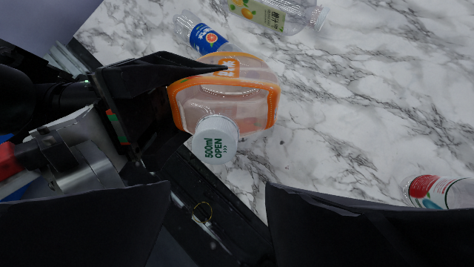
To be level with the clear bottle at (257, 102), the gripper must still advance 6.7 cm.
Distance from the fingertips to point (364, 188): 33.0 cm.
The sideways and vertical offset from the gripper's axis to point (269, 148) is 7.6 cm right and 13.7 cm down.
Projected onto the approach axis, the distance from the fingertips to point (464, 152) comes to 16.9 cm.
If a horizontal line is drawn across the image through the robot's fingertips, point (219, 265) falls below it.
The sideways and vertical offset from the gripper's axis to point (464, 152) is 39.2 cm right and 10.8 cm down.
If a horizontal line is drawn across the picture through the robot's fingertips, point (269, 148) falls above it.
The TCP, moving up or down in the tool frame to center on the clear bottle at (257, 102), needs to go 1.6 cm up.
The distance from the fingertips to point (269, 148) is 27.1 cm.
